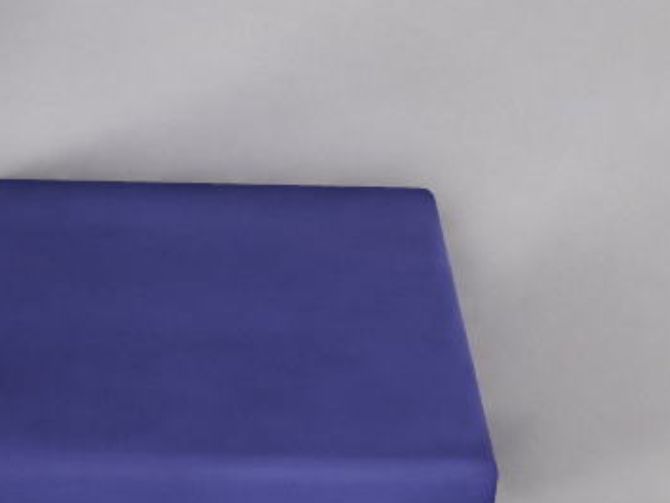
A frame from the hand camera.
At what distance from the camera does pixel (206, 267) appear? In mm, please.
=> approximately 142 mm
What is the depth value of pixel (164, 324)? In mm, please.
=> approximately 131 mm
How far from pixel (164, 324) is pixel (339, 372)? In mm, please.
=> approximately 20 mm
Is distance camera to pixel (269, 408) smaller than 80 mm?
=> no
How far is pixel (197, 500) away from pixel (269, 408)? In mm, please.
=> approximately 12 mm
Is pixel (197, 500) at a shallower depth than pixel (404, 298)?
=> yes
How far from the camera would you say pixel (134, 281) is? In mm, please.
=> approximately 138 mm
